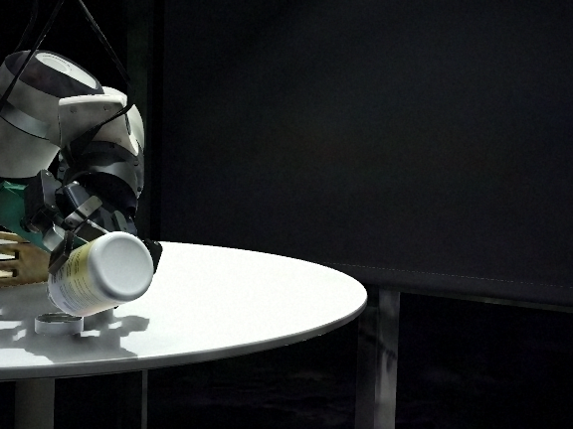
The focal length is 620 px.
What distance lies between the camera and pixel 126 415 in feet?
6.881

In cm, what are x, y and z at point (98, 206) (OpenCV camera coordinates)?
(-17.3, -0.8, 57.4)

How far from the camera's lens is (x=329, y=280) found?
35.77 inches

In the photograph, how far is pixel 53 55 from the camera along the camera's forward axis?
2.275 ft

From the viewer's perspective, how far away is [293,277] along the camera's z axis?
0.918 metres

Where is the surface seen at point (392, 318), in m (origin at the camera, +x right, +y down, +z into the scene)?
(0.307, 0.301, 1.802)

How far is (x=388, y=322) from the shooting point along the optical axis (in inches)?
69.87

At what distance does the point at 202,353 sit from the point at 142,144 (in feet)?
1.029

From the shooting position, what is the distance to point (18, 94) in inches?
25.46

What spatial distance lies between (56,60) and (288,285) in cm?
40.5

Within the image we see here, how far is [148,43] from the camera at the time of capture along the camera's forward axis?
2.081 metres

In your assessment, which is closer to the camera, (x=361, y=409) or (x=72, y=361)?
(x=72, y=361)

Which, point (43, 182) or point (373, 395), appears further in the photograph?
point (373, 395)

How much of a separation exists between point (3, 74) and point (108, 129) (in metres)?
0.135

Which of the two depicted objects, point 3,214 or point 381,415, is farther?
point 381,415

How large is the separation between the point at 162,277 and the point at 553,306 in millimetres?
1057

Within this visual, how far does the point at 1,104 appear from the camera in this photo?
0.580 m
